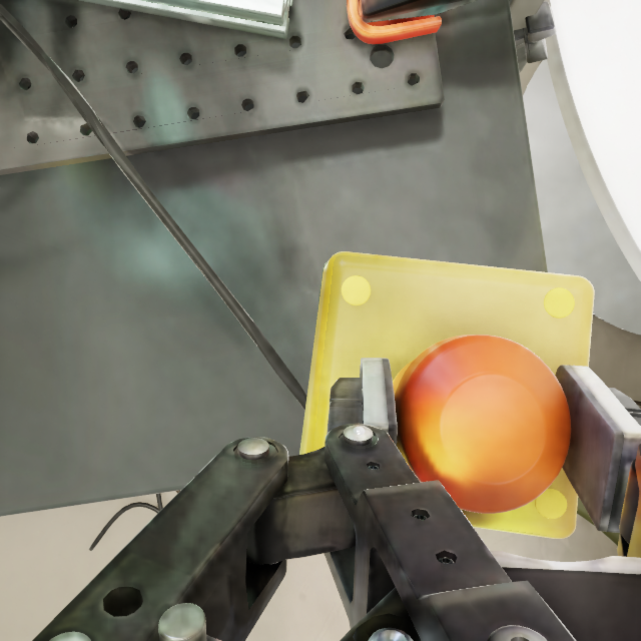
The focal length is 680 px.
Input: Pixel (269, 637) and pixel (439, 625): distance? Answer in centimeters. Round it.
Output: Best guess: 121 centimeters.
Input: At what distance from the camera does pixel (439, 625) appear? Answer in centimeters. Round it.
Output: It's roughly 7 centimeters from the lens.
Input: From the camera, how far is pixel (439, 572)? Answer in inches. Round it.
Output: 3 inches from the camera.
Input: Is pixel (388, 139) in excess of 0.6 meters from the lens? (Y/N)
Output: N
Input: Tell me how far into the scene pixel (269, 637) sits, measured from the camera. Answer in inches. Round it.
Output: 46 inches or so.
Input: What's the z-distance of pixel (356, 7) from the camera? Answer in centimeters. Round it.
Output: Looks like 30 centimeters.
